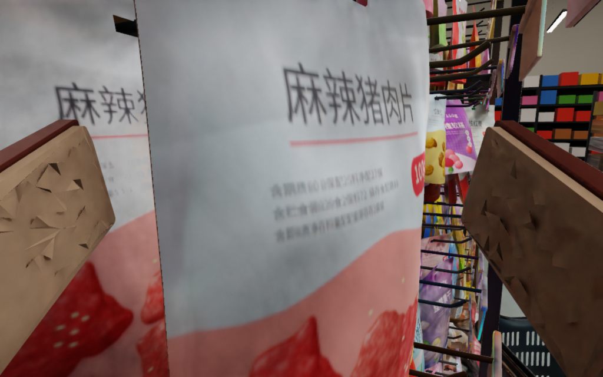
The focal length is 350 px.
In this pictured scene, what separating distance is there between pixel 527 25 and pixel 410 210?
211 millimetres

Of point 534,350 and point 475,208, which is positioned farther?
point 534,350

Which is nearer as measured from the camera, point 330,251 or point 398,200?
point 330,251

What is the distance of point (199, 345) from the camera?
80 millimetres

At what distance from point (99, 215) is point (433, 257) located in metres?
0.76

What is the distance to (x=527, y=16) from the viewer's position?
0.803 feet

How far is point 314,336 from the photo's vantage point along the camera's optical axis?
9.8cm

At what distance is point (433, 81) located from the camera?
688 millimetres

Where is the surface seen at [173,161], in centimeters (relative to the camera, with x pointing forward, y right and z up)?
(7.0, -2.6, 0.5)

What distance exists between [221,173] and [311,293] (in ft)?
0.14

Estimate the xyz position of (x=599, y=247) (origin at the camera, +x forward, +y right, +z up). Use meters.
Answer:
(0.042, 0.035, -0.007)

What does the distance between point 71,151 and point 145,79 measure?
18 mm

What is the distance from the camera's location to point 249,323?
0.09m

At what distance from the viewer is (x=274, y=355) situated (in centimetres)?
9.0

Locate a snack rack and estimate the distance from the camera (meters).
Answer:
(471, 87), 0.552 meters

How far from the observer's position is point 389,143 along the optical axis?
0.13m

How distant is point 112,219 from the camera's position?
7.6 centimetres

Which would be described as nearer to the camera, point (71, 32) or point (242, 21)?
point (242, 21)
